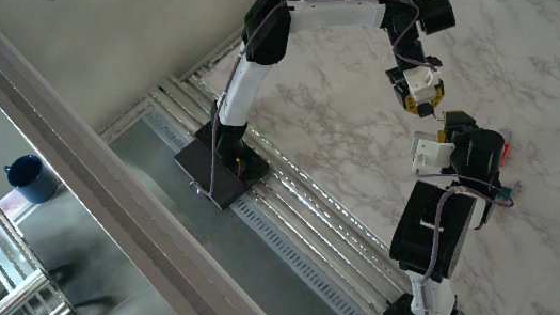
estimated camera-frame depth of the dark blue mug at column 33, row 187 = 1.75m
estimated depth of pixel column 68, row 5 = 1.60m
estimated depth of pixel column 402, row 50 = 1.50m
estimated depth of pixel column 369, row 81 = 1.78m
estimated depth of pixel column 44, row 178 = 1.76m
